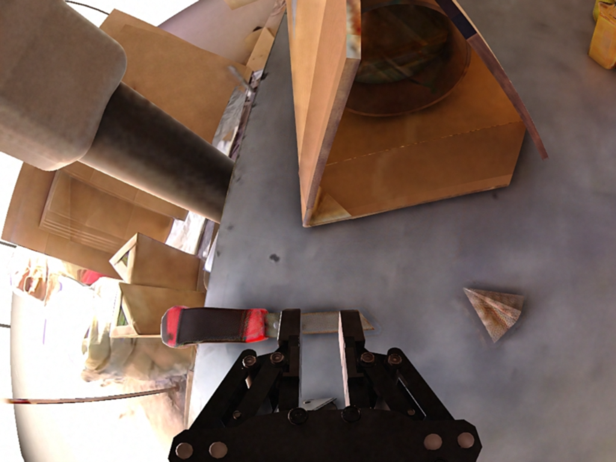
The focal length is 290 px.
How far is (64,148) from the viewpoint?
23.7 cm

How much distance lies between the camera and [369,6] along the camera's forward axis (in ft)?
0.429

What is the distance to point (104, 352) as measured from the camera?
92.0cm

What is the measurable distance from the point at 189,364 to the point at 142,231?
72.9 cm

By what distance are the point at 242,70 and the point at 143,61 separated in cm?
60.6

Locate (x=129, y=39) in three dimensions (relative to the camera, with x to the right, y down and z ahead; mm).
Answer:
(-1088, -1164, 1279)

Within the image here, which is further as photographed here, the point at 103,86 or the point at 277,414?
the point at 103,86

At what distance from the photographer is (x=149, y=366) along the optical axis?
1080 millimetres

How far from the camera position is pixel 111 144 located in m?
0.310

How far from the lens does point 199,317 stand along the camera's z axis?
254mm

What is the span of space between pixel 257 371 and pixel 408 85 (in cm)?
25.6

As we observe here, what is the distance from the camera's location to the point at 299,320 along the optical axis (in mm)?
115

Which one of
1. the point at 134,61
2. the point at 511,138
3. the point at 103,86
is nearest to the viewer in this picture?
the point at 511,138

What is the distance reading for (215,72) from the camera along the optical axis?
4.851 ft

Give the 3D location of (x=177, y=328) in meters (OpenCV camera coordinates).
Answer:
(-0.132, 0.098, 0.264)

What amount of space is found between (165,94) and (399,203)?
5.314 ft

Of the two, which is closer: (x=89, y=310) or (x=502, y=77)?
(x=502, y=77)
